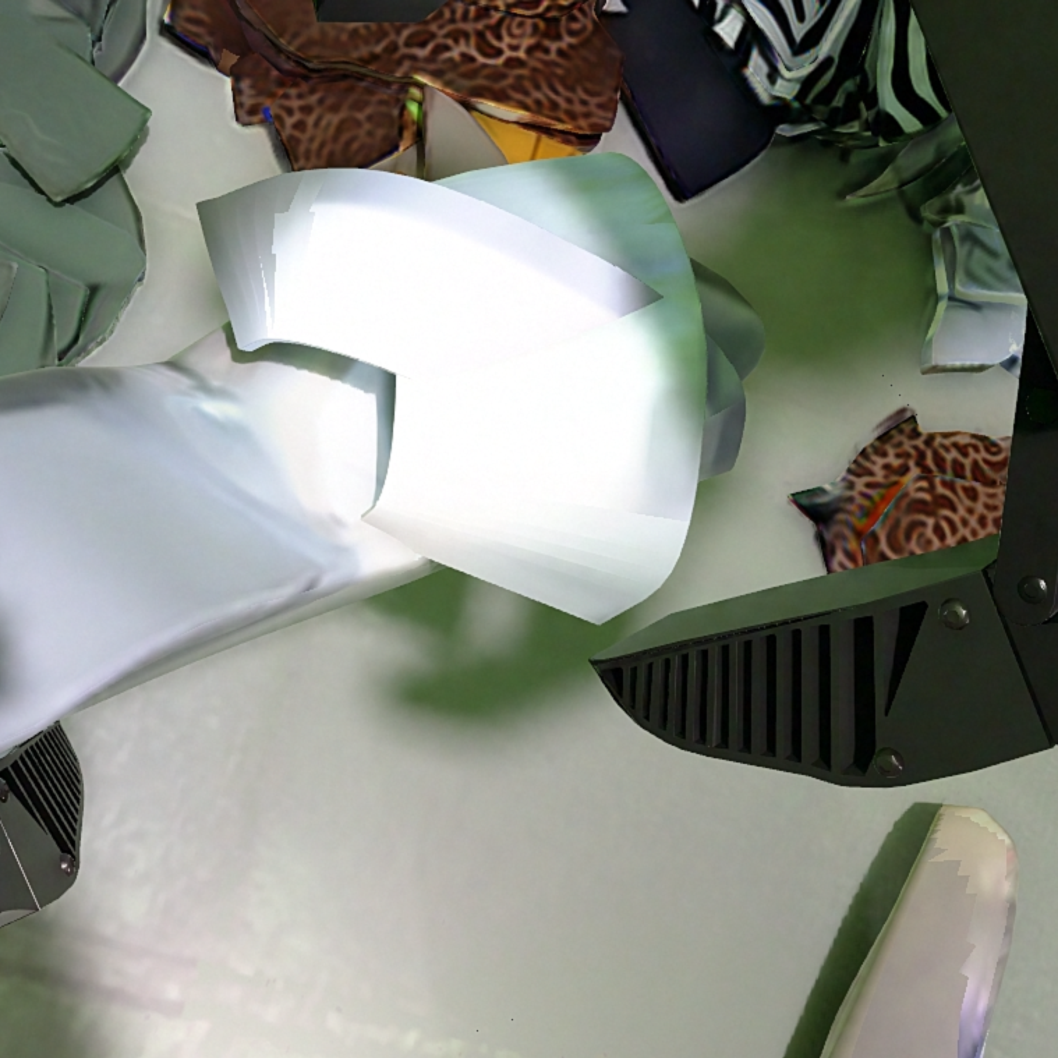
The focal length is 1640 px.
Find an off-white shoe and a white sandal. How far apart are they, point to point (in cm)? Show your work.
Off-white shoe: pixel (968, 922), depth ≈ 51.8 cm
White sandal: pixel (524, 424), depth ≈ 29.5 cm
Difference across the image ≈ 20.2 cm
Depth difference = 51.8 - 29.5 = 22.3 cm
Total distance = √(difference across the image² + depth difference²) = √(20.2² + 22.3²) = 30.1 cm
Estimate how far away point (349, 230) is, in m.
0.289
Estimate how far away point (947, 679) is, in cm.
19.3
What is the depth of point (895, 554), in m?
0.621
